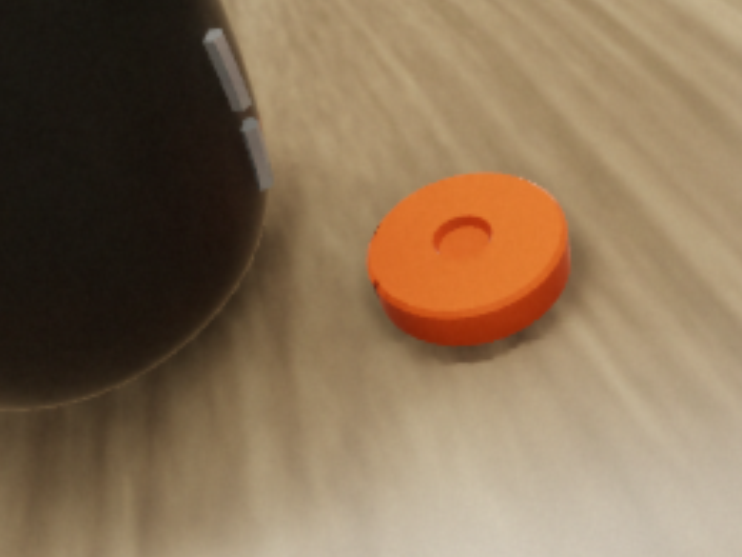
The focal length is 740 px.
1. How wide do my fingers need to spread to hold the orange cap at column 432, row 249?
1) 35 millimetres
2) 16 millimetres
1
